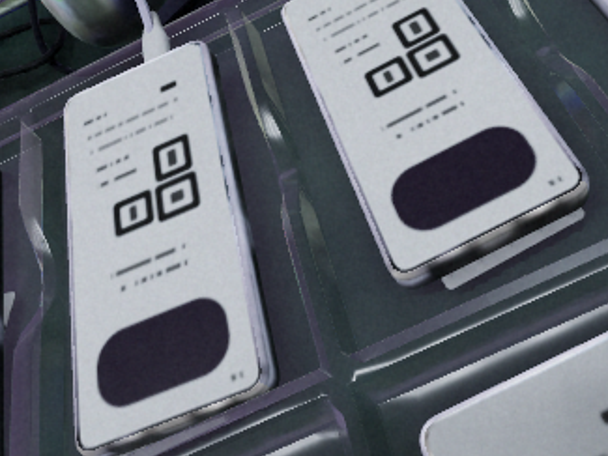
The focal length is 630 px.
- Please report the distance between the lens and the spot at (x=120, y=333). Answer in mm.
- 202 mm or so.
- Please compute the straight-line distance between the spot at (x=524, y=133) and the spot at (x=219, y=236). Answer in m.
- Roughly 0.099 m in a straight line.
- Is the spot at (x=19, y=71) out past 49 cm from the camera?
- Nope
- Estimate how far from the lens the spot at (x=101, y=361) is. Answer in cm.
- The spot at (x=101, y=361) sits about 20.1 cm away.
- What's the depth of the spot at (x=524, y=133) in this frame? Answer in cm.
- The spot at (x=524, y=133) sits about 17.7 cm away.
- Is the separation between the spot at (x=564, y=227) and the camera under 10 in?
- Yep
